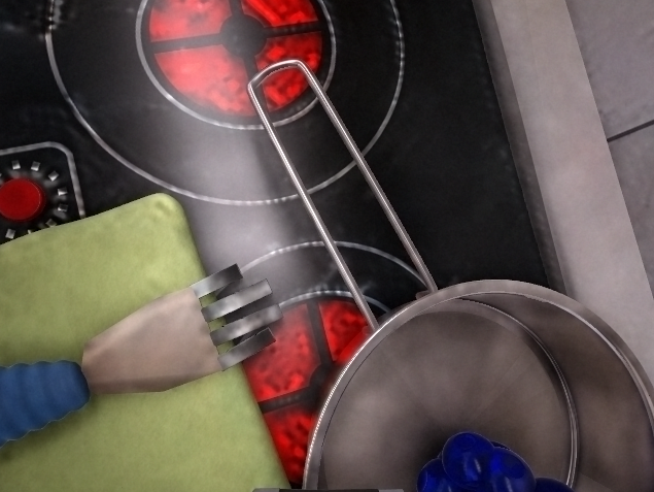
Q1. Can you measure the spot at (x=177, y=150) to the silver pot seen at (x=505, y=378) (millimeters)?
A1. approximately 127 millimetres

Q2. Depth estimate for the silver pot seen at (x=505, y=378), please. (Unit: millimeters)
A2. approximately 130 millimetres

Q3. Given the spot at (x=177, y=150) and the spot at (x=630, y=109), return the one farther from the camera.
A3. the spot at (x=630, y=109)

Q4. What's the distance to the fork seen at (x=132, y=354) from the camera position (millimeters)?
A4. approximately 104 millimetres

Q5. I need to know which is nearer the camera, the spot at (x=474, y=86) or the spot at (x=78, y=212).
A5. the spot at (x=78, y=212)

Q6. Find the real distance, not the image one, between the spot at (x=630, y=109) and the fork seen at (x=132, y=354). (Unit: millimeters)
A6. approximately 181 millimetres

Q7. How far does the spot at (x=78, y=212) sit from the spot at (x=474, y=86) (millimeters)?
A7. approximately 135 millimetres

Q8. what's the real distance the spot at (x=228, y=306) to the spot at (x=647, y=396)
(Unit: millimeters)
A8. approximately 117 millimetres

